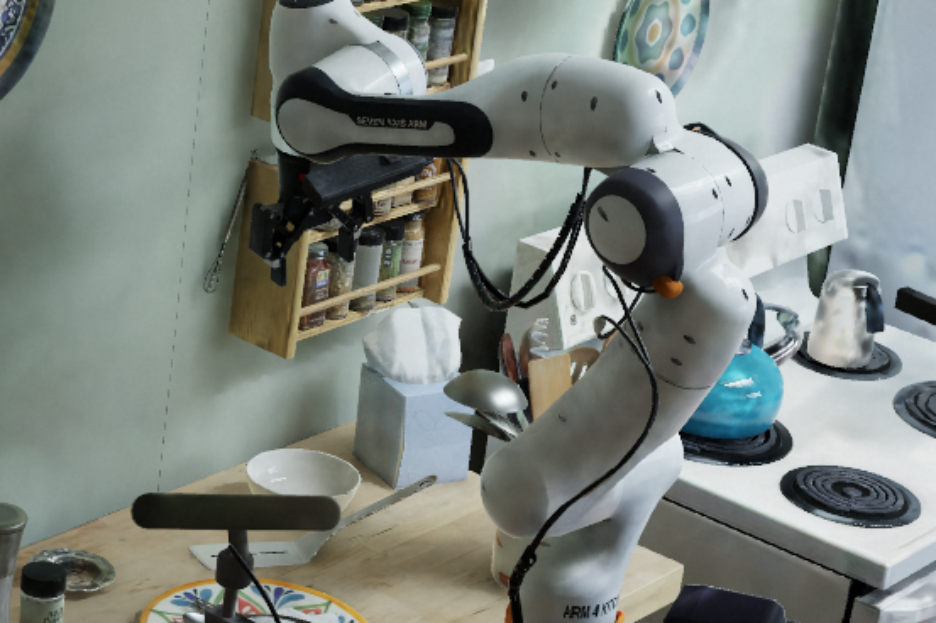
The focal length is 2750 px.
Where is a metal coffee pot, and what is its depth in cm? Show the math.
Position in the image: (853, 305)
Endpoints: (837, 367), (863, 271)
Span in the image = sqrt((863 - 837)^2 + (367 - 271)^2) = 99 px
True span: about 14.8 cm
Depth = focal length * true span / span in the image = 2750 * 14.8 / 99 = 411.1 cm
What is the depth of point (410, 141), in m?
2.765
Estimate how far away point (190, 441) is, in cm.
345.1
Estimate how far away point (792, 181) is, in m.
4.208
